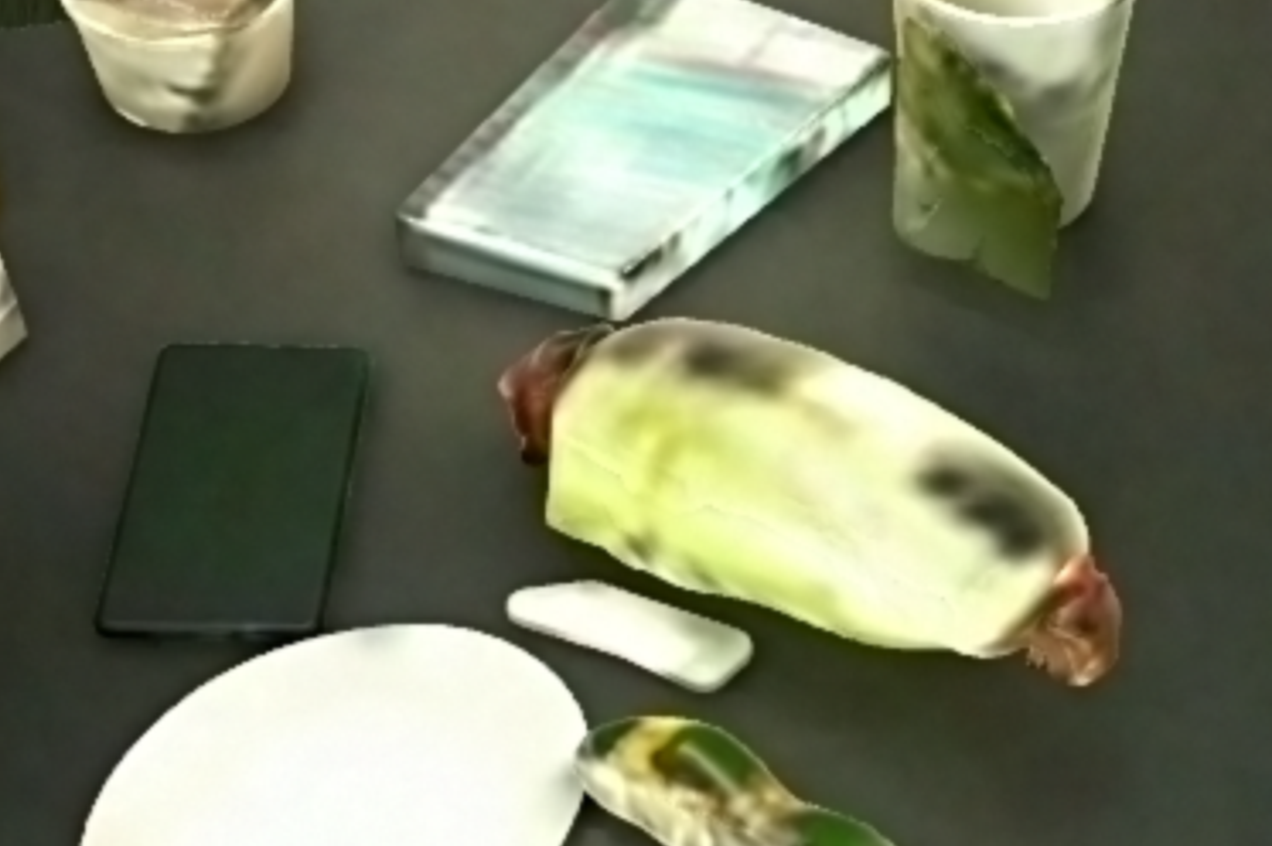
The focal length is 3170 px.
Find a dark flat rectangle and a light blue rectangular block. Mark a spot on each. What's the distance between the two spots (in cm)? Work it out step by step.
Dark flat rectangle: at (284, 448), depth ~ 140.9 cm
Light blue rectangular block: at (625, 182), depth ~ 151.3 cm
Gap across the image ~ 19.0 cm
Depth gap = 151.3 - 140.9 = 10.4 cm
Distance = sqrt(gap across the image**2 + depth gap**2) = sqrt(19.0**2 + 10.4**2) = 21.7 cm
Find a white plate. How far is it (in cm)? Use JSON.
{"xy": [414, 745], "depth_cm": 131.3}
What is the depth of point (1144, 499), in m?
1.438
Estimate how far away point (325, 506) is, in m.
1.388
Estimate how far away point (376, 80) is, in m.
1.597
